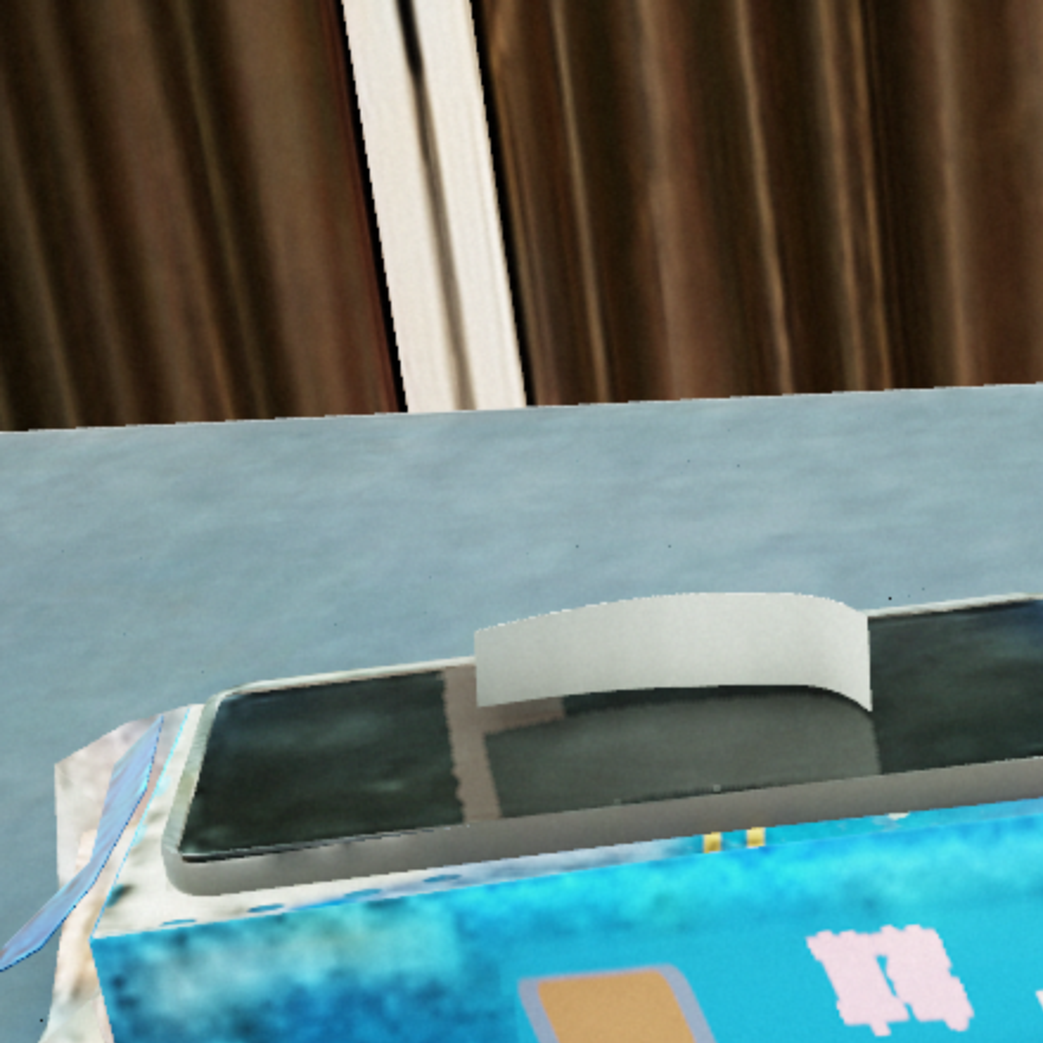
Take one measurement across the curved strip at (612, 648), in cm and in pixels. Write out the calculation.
True size ≈ 7.0 cm
Edges: (474, 647), (867, 652)
Size in pixels = √((867 - 474)² + (652 - 647)²) = 393 px
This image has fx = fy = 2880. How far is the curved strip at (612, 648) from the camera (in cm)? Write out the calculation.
Distance = focal length · true size / size in pixels = 2880 · 7.0 / 393 = 51.3 cm
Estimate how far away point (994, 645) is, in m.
0.530
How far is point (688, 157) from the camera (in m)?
1.302
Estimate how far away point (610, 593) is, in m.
0.717
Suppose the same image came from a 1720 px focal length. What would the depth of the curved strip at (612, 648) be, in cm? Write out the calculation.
Distance = focal length · true size / size in pixels = 1720 · 7.0 / 393 = 30.6 cm
